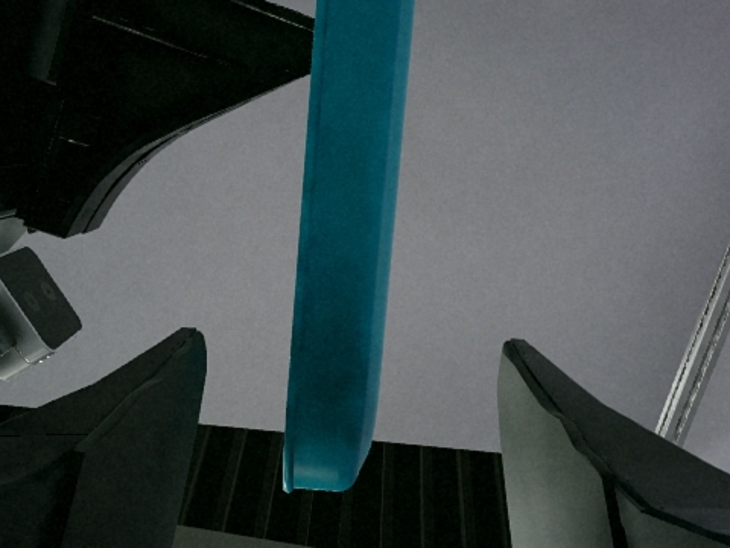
I'd like the distance from the camera to the teal tray at (x=338, y=338). No need to be exact. Answer in a sentence. -> The teal tray at (x=338, y=338) appears at a camera distance of 13 cm.
At what distance from the camera does the spot at (x=356, y=308) appear? No need to be exact. Answer in a sentence. -> The spot at (x=356, y=308) appears at a camera distance of 13 cm.
What's the 3D distance the teal tray at (x=338, y=338) to the spot at (x=598, y=146)? No need to be exact. Answer in a sentence. -> Taking depth into account, the teal tray at (x=338, y=338) and the spot at (x=598, y=146) are 78 cm apart.
I need to know: is the spot at (x=14, y=197) nearer the camera than the spot at (x=414, y=52) is? Answer yes or no. -> yes
What depth would a depth sensor at the camera report for the spot at (x=327, y=486)? No need to be exact. Answer in a sentence. -> From where the picture was taken, the spot at (x=327, y=486) is about 14 cm away.
From the camera, how far is the spot at (x=107, y=67)? No need to be exact. Answer in a sentence. -> Measured from the camera, the spot at (x=107, y=67) is 29 cm away.
Compute the depth of the spot at (x=598, y=146) in camera coordinates. No need to be exact. Answer in a sentence. -> The spot at (x=598, y=146) appears at a camera distance of 86 cm.
Estimate the distance between the camera and the spot at (x=300, y=127). No need to be exact. Answer in a sentence. -> The camera sees the spot at (x=300, y=127) at a depth of 86 cm.
